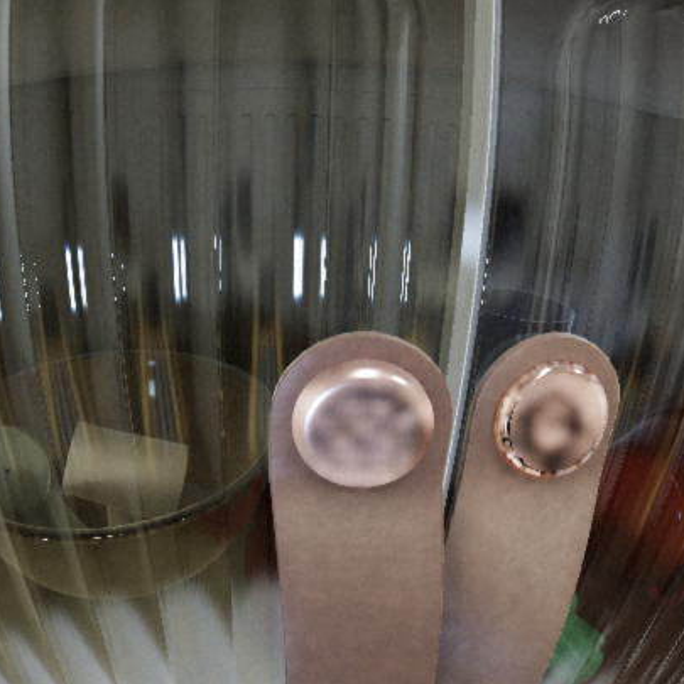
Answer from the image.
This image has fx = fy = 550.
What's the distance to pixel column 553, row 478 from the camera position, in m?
0.068 m.

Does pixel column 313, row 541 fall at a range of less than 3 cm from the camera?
No.

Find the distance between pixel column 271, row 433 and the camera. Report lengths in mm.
61 mm.

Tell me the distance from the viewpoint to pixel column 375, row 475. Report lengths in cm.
6.1 cm.

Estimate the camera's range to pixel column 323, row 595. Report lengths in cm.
6.0 cm.

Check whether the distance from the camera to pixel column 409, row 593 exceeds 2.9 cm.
Yes.

